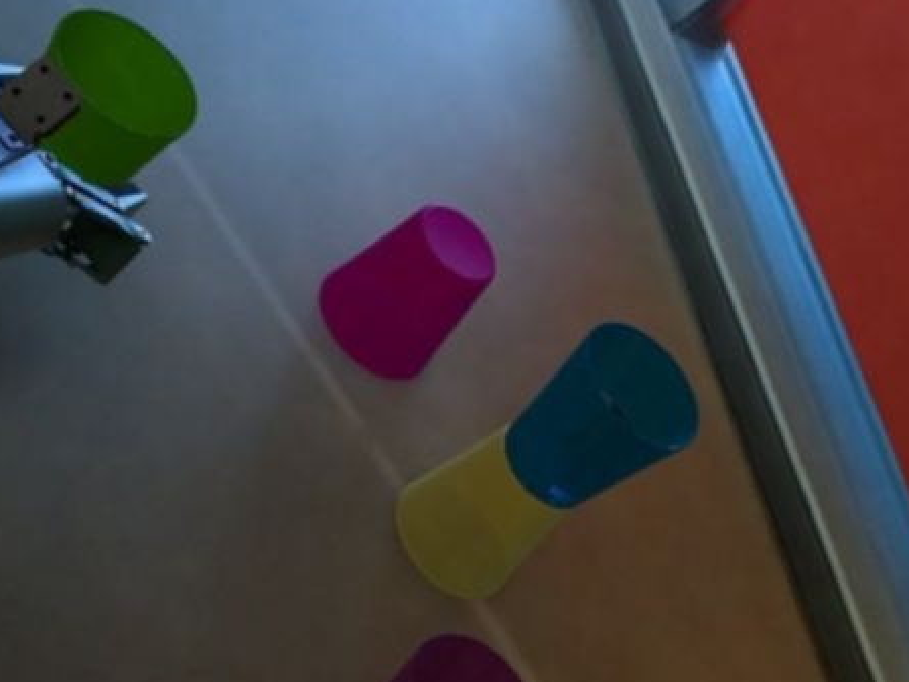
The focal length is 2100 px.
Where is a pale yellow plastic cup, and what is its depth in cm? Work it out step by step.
Pixel: (469, 559)
Edges: (442, 464), (514, 570)
Apparent size = √((514 − 442)² + (570 − 464)²) = 128 px
Actual size ≈ 7.1 cm
Depth = focal length × actual size ÷ apparent size = 2100 × 7.1 ÷ 128 = 116.5 cm
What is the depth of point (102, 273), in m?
1.022
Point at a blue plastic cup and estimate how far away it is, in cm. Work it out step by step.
Pixel: (571, 453)
Edges: (507, 459), (678, 365)
Apparent size = √((678 − 507)² + (459 − 365)²) = 195 px
Actual size ≈ 10.4 cm
Depth = focal length × actual size ÷ apparent size = 2100 × 10.4 ÷ 195 = 112.0 cm
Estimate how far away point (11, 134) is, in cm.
94.1
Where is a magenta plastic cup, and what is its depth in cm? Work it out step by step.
Pixel: (400, 279)
Edges: (345, 352), (474, 223)
Apparent size = √((474 − 345)² + (352 − 223)²) = 182 px
Actual size ≈ 10.5 cm
Depth = focal length × actual size ÷ apparent size = 2100 × 10.5 ÷ 182 = 121.2 cm
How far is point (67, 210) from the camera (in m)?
0.976
